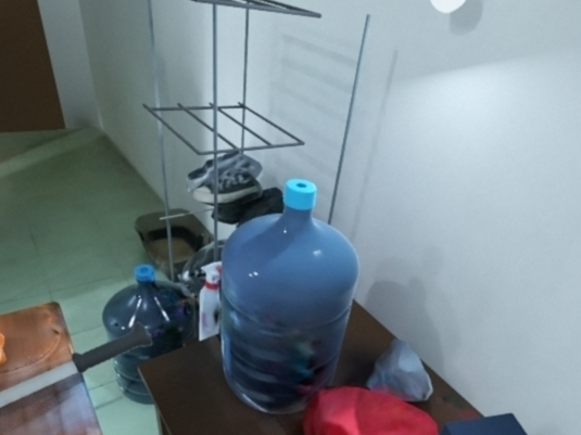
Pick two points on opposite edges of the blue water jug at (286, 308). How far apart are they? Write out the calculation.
Actual size ≈ 26.0 cm
Edges: (221, 307), (350, 309)
Size in pixels = √((350 − 221)² + (309 − 307)²) = 129 px
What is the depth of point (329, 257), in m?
0.735
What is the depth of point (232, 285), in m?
0.724
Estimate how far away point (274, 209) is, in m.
1.253
